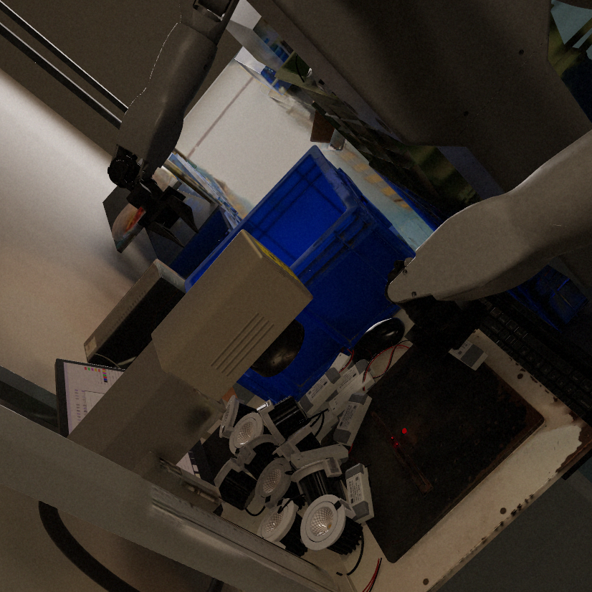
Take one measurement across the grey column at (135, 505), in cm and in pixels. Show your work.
Real size ≈ 7.7 cm
Opposite edges: (120, 536), (148, 480)
Size in the image = sqrt((148 - 120)^2 + (536 - 480)^2) = 63 px
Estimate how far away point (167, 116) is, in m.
1.472
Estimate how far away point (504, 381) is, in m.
1.043
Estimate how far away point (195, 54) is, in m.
1.444
